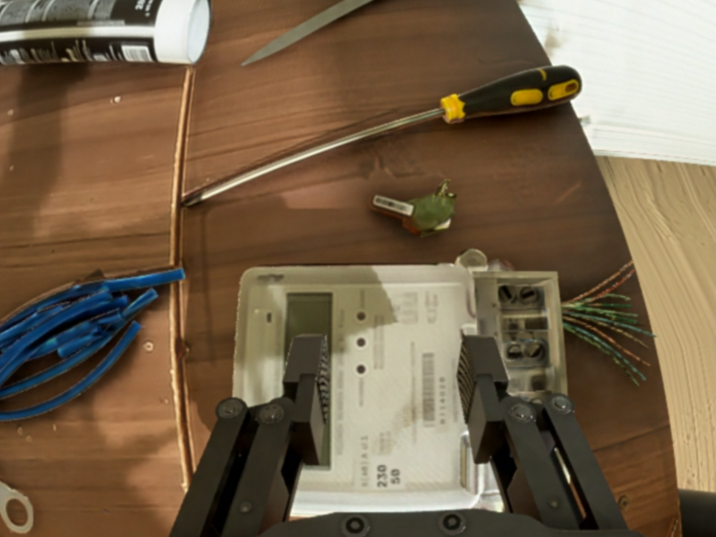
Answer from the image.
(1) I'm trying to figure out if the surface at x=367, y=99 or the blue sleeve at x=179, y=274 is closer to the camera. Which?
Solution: the blue sleeve at x=179, y=274
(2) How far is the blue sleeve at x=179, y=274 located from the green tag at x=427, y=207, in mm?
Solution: 124 millimeters
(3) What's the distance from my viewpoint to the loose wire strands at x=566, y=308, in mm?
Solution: 186 millimeters
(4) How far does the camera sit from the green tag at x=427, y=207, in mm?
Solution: 196 millimeters
